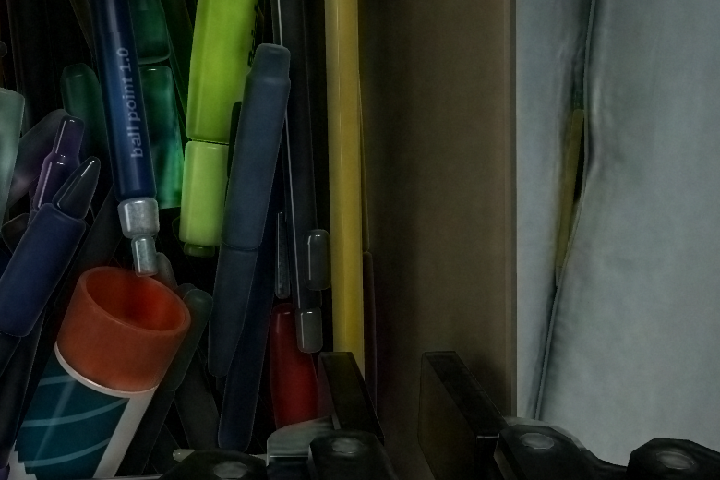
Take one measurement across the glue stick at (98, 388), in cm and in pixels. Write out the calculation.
Real span ≈ 2.5 cm
Edges: (45, 367), (147, 407)
Apparent span = sqrt((147 - 45)^2 + (407 - 367)^2) = 110 px
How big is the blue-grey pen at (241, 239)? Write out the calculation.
Real span ≈ 8.1 cm
Edges: (219, 376), (274, 44)
Apparent span = sqrt((274 - 219)^2 + (376 - 44)^2) = 337 px
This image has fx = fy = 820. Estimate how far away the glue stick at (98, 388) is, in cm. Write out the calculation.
Distance = focal length * real span / apparent span = 820 * 2.5 / 110 = 18.6 cm
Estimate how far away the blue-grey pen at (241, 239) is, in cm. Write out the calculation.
Distance = focal length * real span / apparent span = 820 * 8.1 / 337 = 19.7 cm
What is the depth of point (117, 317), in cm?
19.9
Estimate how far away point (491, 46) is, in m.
0.153
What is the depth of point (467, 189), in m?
0.168
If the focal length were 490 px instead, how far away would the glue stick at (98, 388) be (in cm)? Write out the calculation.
Distance = focal length * real span / apparent span = 490 * 2.5 / 110 = 11.1 cm
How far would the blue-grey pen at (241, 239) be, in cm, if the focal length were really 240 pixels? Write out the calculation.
Distance = focal length * real span / apparent span = 240 * 8.1 / 337 = 5.8 cm
